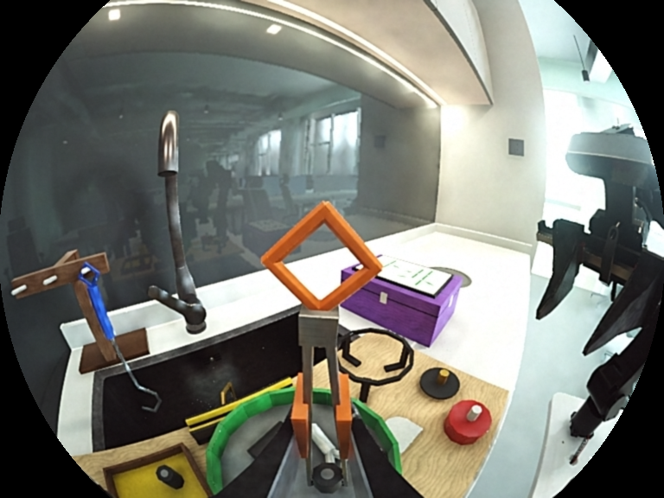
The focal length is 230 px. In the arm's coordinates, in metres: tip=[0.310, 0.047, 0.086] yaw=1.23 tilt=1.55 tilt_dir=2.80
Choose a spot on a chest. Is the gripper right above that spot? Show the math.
Chest: at (389, 303)
Where the gripper would land: (325, 474)
Offset right in the picture ≈ 0.113 m
Offset up in the picture ≈ 0.301 m
Picture right, in the arm's axes = (cos(yaw), sin(yaw)) = (cos(1.23), sin(1.23)) = (0.334, 0.942)
Picture up, in the arm's axes = (-sin(yaw), cos(yaw)) = (-0.942, 0.334)
Move = offset right * picture right + offset up * picture up = 0.113 * (0.334, 0.942) + 0.301 * (-0.942, 0.334) = (-0.246, 0.207) m
Target = tip + move = (0.310, 0.047) + (-0.246, 0.207) = (0.064, 0.254) m
Length of the move = sqrt((-0.246)^2 + 0.207^2) = 0.322 m
Lined up (within 0.02 m)? 0.322 >= 0.02, so no
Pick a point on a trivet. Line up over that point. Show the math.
Trivet: at (392, 379)
Where the gripper would land: (325, 474)
Offset right in the picture ≈ 0.079 m
Offset up in the picture ≈ 0.116 m
Picture right, in the arm's axes = (cos(yaw), sin(yaw)) = (cos(1.23), sin(1.23)) = (0.334, 0.942)
Picture up, in the arm's axes = (-sin(yaw), cos(yaw)) = (-0.942, 0.334)
Move = offset right * picture right + offset up * picture up = 0.079 * (0.334, 0.942) + 0.116 * (-0.942, 0.334) = (-0.083, 0.113) m
Target = tip + move = (0.310, 0.047) + (-0.083, 0.113) = (0.227, 0.160) m
Length of the move = sqrt((-0.083)^2 + 0.113^2) = 0.140 m
Lined up before moving (within 0.02 m)? 0.140 >= 0.02, so no
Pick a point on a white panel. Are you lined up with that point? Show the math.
White panel: at (414, 282)
Where the gripper would land: (325, 474)
Offset right in the picture ≈ 0.161 m
Offset up in the picture ≈ 0.314 m
Picture right, in the arm's axes = (cos(yaw), sin(yaw)) = (cos(1.23), sin(1.23)) = (0.334, 0.942)
Picture up, in the arm's axes = (-sin(yaw), cos(yaw)) = (-0.942, 0.334)
Move = offset right * picture right + offset up * picture up = 0.161 * (0.334, 0.942) + 0.314 * (-0.942, 0.334) = (-0.242, 0.257) m
Target = tip + move = (0.310, 0.047) + (-0.242, 0.257) = (0.068, 0.304) m
Length of the move = sqrt((-0.242)^2 + 0.257^2) = 0.353 m
Lined up (within 0.02 m)? 0.353 >= 0.02, so no
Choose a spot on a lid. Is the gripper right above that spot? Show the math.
Lid: at (471, 424)
Where the gripper would land: (325, 474)
Offset right in the picture ≈ 0.167 m
Offset up in the picture ≈ 0.042 m
Picture right, in the arm's axes = (cos(yaw), sin(yaw)) = (cos(1.23), sin(1.23)) = (0.334, 0.942)
Picture up, in the arm's axes = (-sin(yaw), cos(yaw)) = (-0.942, 0.334)
Move = offset right * picture right + offset up * picture up = 0.167 * (0.334, 0.942) + 0.042 * (-0.942, 0.334) = (0.016, 0.171) m
Target = tip + move = (0.310, 0.047) + (0.016, 0.171) = (0.326, 0.218) m
Length of the move = sqrt(0.016^2 + 0.171^2) = 0.172 m
Lined up (within 0.02 m)? 0.172 >= 0.02, so no
